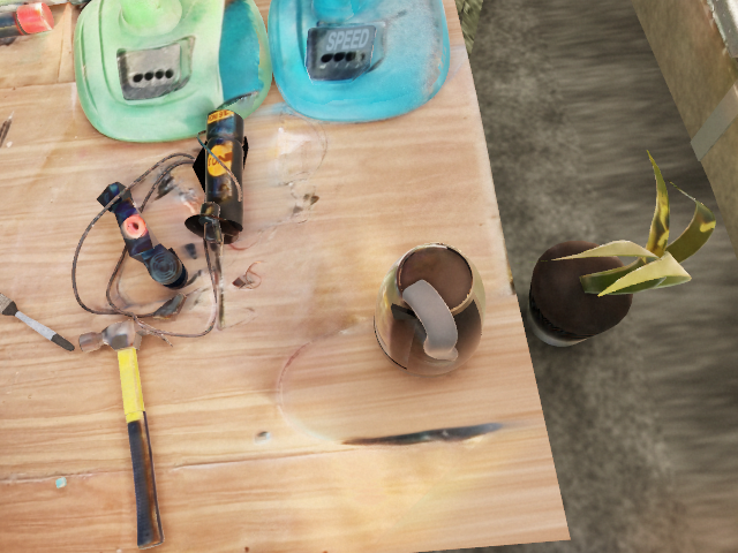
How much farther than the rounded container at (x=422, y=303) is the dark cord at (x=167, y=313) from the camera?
24.0 cm.
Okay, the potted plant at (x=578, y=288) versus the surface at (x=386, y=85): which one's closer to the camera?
The surface at (x=386, y=85).
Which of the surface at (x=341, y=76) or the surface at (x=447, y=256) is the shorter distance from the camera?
The surface at (x=447, y=256).
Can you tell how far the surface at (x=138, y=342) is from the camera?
93.4 cm.
